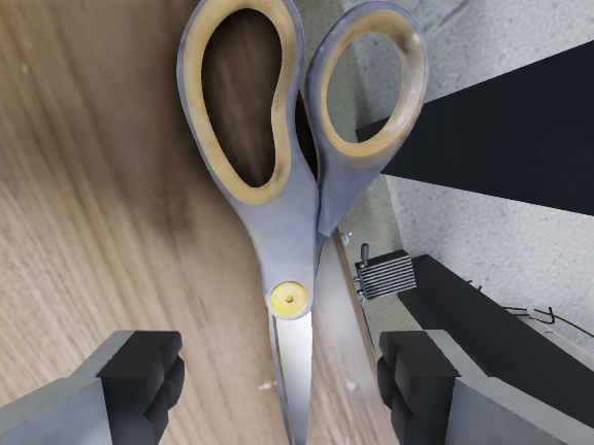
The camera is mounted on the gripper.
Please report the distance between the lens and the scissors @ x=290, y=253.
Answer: 10.4 cm
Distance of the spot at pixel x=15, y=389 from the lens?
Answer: 12.7 cm
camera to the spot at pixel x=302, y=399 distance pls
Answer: 12.7 cm
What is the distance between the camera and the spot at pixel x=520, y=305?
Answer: 111.4 cm
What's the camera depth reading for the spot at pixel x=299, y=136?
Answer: 10.5 cm
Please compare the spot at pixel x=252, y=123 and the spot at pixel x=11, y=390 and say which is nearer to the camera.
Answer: the spot at pixel x=252, y=123
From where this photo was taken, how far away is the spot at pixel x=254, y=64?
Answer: 9.9 cm
